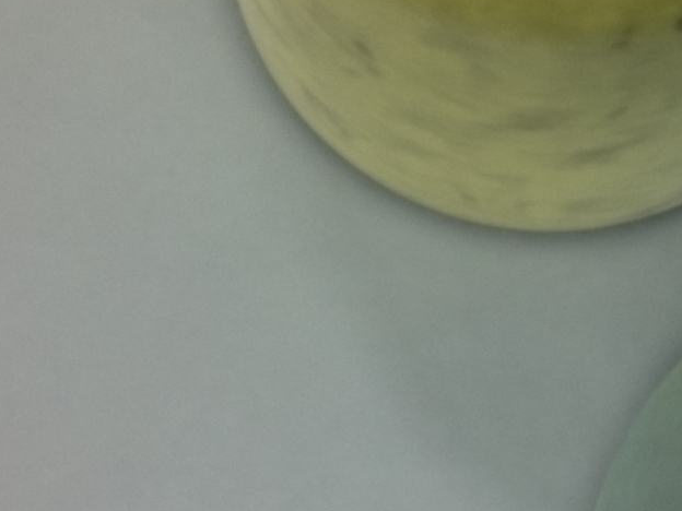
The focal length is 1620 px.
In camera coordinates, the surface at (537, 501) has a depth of 8 inches.
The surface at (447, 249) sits 8 inches from the camera.
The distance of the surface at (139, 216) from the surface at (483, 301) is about 2 inches.
